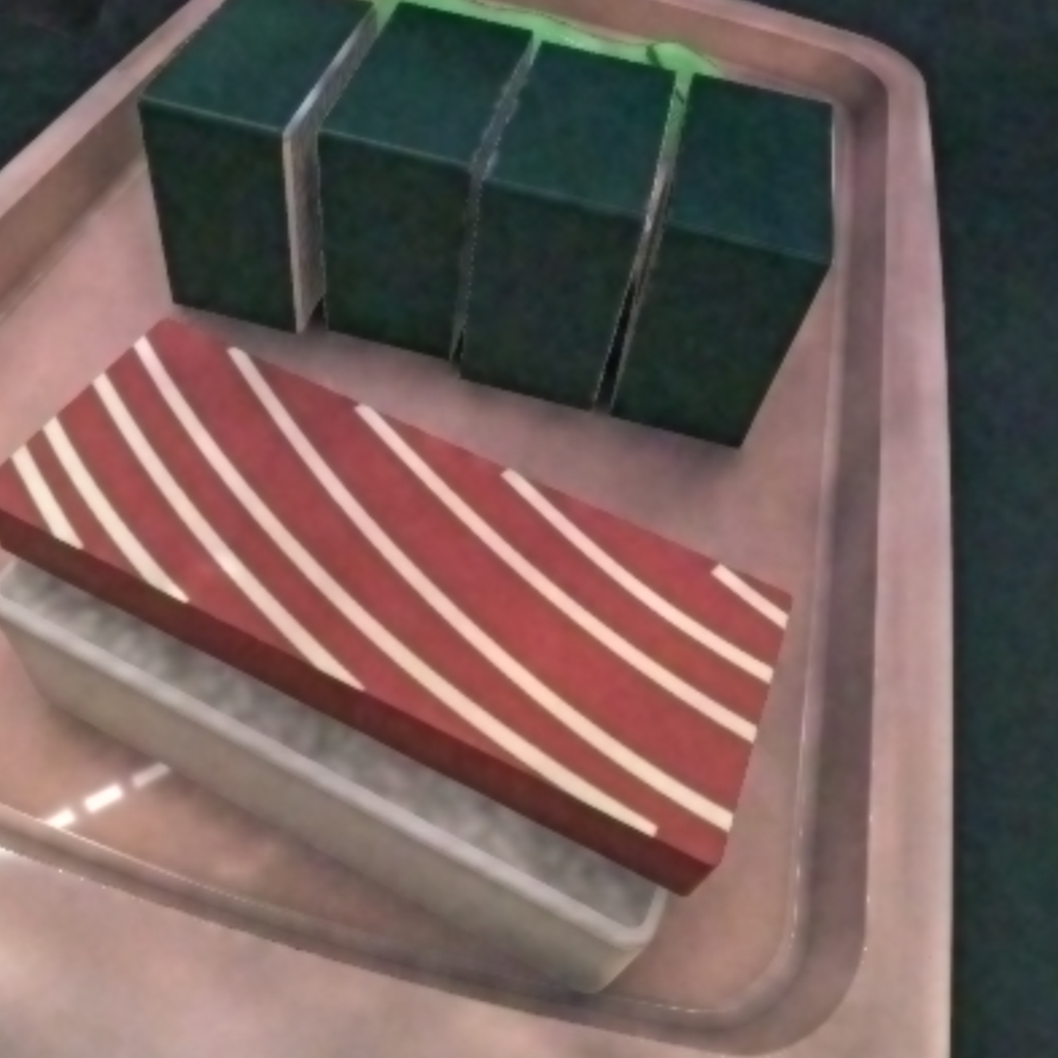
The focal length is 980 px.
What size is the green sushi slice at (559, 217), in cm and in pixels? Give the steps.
Real size: about 5.1 cm
Edges: (516, 392), (601, 54)
Size in the image = sqrt((601 - 516)^2 + (392 - 54)^2) = 349 px
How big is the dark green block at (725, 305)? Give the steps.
Real size: about 5.2 cm
Edges: (692, 437), (781, 91)
Size in the image = sqrt((781 - 692)^2 + (437 - 91)^2) = 357 px
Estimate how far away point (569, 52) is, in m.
0.143
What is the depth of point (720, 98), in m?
0.140
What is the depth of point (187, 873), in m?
0.101
